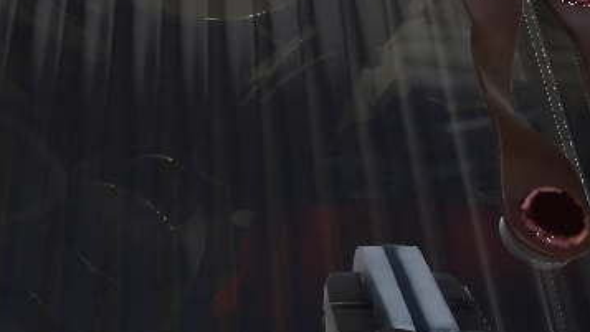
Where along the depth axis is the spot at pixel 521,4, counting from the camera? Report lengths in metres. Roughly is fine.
0.24 metres
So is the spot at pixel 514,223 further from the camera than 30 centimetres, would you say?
no
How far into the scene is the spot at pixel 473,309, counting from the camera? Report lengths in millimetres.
149 millimetres
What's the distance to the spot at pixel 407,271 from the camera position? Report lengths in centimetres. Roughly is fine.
15 centimetres
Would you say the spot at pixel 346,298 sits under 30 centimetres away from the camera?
yes
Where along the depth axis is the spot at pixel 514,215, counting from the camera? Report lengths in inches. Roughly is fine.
8 inches
